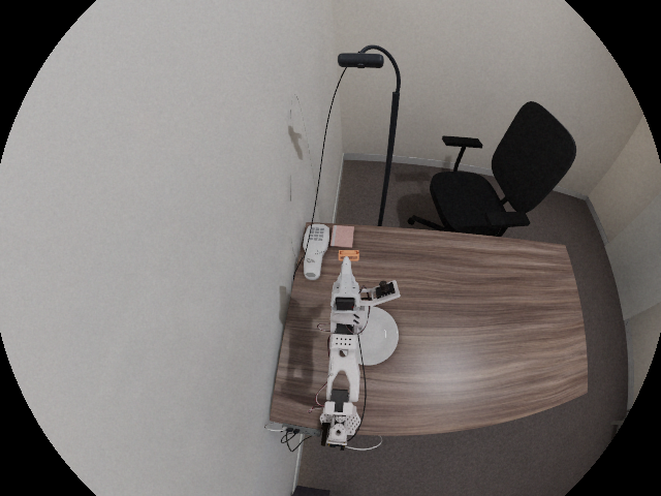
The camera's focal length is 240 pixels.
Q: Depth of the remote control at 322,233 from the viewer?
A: 80.3 cm
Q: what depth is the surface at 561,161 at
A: 64.7 cm
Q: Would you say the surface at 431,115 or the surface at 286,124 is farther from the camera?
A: the surface at 431,115
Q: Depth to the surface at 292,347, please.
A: 64.2 cm
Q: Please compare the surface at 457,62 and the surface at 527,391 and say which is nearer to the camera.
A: the surface at 527,391
